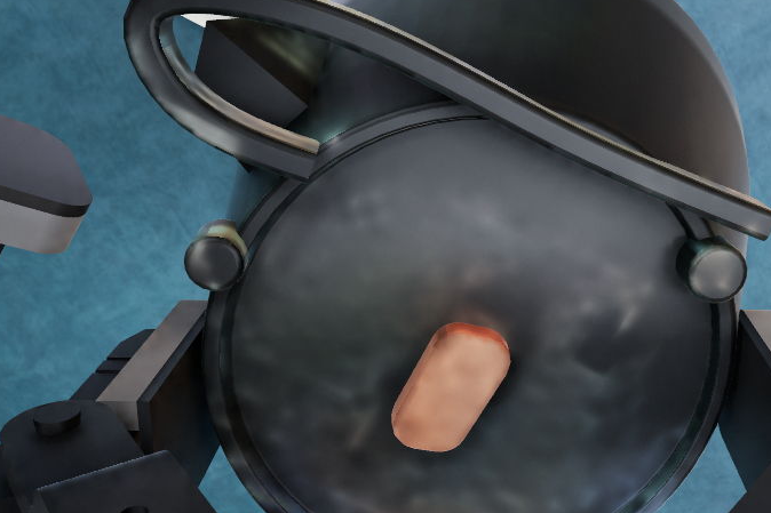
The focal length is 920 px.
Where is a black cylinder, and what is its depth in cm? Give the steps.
Location: (450, 317)
Endpoints: (200, 287), (765, 204)
Size in the image = sqrt((765 - 200)^2 + (287 - 204)^2) = 571 px
True size: about 7.7 cm
Depth = focal length * true size / size in the image = 920 * 7.7 / 571 = 12.4 cm
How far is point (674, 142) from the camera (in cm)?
13.6
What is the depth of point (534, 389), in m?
0.139
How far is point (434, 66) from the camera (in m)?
0.116
